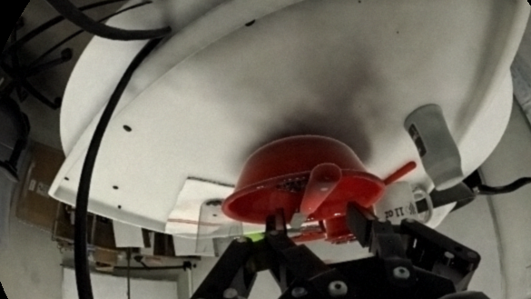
how far do my fingers have to go to hit the spot at pixel (123, 168), each way
A: 9 inches right; 1 inch down; 3 inches forward
B: 9 inches right; 1 inch up; 3 inches forward
C: 9 inches left; 1 inch down; 3 inches forward
D: 9 inches left; 1 inch up; 3 inches forward
D
Tell me which is closer to the gripper: the spot at pixel (193, 166) or the spot at pixel (408, 155).
A: the spot at pixel (408, 155)
B: the spot at pixel (193, 166)
B
